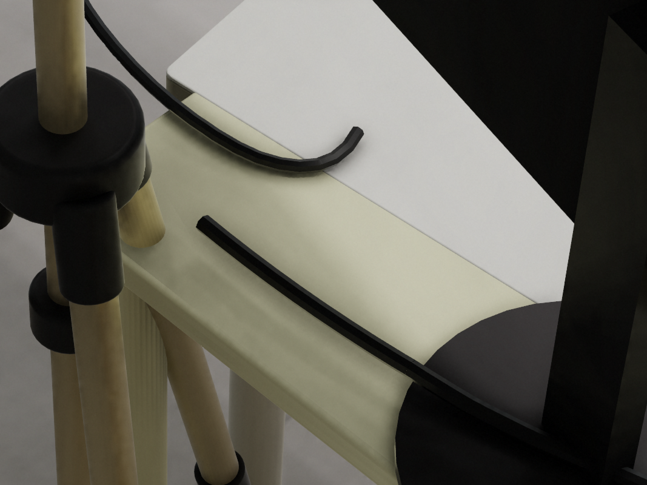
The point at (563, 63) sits 1.26 m from the camera.
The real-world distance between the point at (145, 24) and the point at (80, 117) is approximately 1.29 m.
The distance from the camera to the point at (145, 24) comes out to 2.60 m.
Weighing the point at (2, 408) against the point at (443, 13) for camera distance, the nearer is the point at (443, 13).
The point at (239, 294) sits 1.44 m from the camera.
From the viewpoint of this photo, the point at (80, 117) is 1.32 m away.
